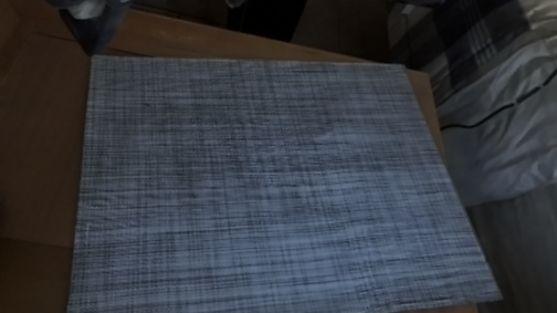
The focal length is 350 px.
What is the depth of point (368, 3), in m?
1.645
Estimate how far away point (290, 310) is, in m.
0.333
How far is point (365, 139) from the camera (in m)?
0.449
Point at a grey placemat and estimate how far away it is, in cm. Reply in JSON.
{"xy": [213, 150], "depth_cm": 40.5}
